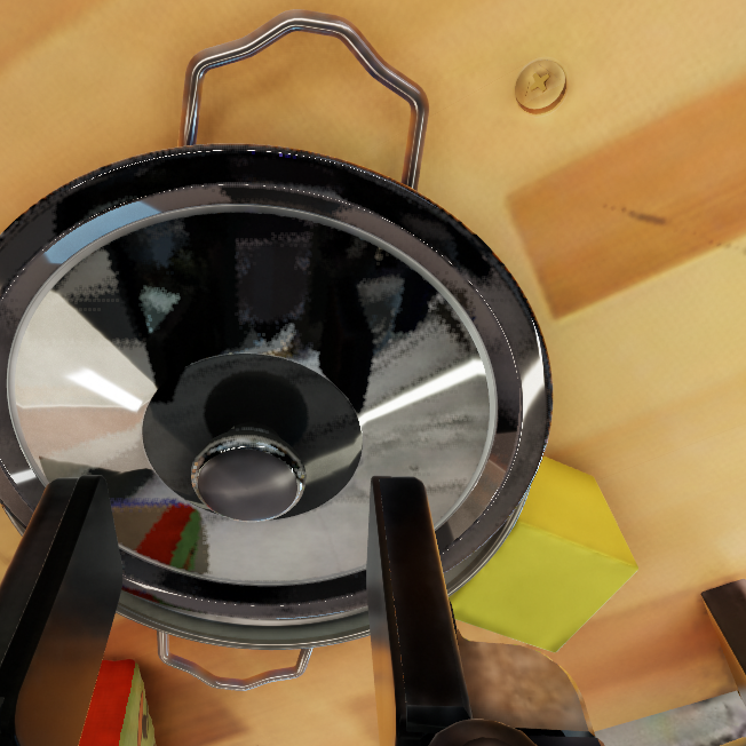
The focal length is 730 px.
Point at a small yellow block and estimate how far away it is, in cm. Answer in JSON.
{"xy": [539, 566], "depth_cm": 14.5}
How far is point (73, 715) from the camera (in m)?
0.087
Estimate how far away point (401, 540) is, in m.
0.088
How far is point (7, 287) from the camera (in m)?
0.106
